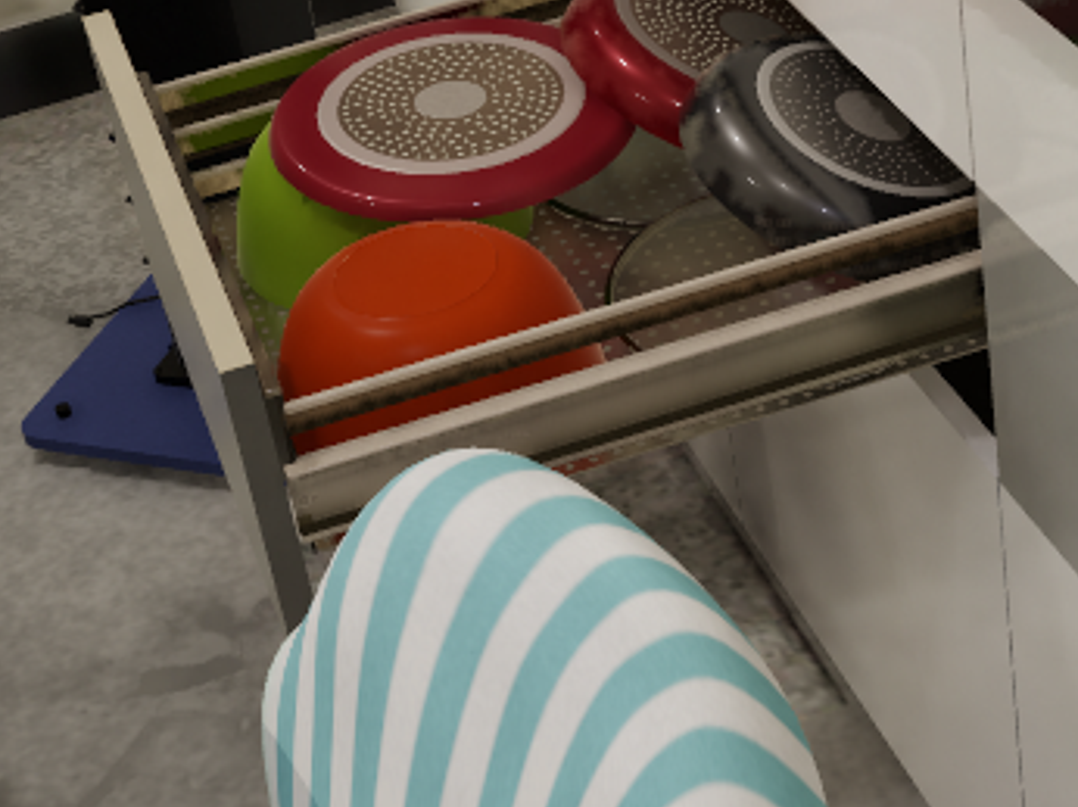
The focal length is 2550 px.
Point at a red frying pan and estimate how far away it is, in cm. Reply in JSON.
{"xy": [419, 126], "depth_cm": 179.5}
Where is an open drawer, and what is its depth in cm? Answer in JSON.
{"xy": [151, 148], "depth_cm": 172.0}
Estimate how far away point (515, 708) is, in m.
0.890
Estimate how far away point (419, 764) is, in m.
0.944
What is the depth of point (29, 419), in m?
2.635
